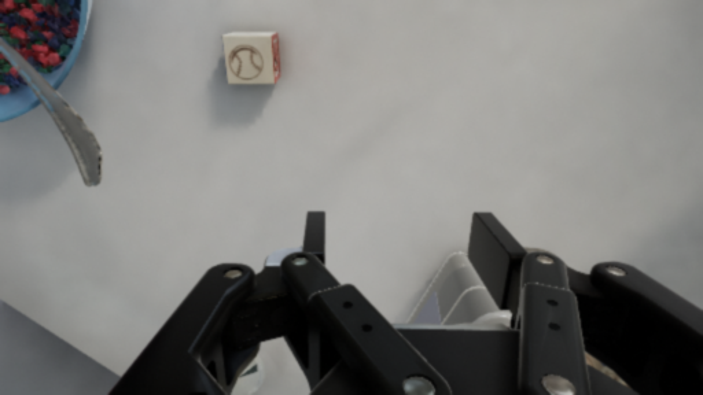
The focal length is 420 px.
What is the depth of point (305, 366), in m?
0.114
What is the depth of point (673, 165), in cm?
33.4
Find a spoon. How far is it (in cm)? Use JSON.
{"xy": [73, 136], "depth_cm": 20.3}
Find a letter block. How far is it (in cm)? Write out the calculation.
Pixel: (257, 62)
Opposite edges: (223, 59), (280, 56)
Apparent span = sqrt((280 - 223)^2 + (59 - 56)^2) = 57 px
Actual span ≈ 3.6 cm
Distance from the camera = focal length * actual span / apparent span = 420 * 3.6 / 57 = 26.5 cm
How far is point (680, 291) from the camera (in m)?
0.389
